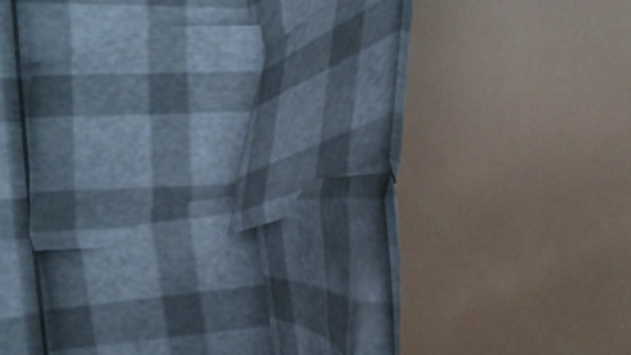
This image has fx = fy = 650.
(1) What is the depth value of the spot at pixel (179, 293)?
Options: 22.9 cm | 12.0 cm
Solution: 22.9 cm
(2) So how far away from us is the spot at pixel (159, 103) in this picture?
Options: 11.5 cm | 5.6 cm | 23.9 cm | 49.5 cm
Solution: 23.9 cm
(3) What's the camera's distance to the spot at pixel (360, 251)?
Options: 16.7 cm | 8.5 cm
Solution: 16.7 cm
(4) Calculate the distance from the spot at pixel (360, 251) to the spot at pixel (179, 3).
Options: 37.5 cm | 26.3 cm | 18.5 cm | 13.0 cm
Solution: 13.0 cm
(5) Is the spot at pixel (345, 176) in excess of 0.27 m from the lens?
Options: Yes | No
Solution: No
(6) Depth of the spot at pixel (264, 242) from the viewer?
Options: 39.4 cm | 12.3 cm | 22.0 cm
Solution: 22.0 cm
